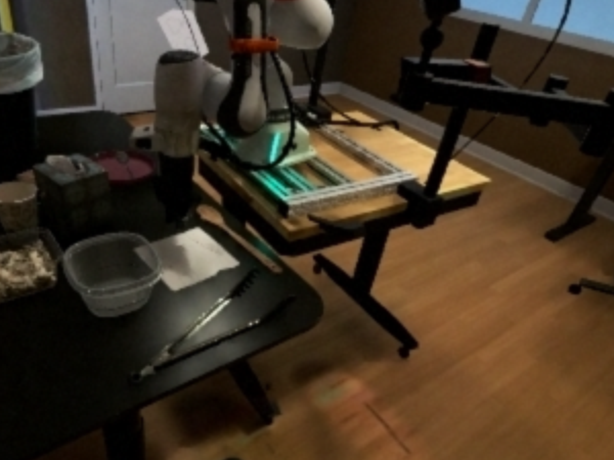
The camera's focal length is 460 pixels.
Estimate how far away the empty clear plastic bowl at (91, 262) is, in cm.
78.4
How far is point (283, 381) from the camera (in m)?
1.66
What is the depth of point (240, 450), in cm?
142.1
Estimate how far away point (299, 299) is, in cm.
91.6
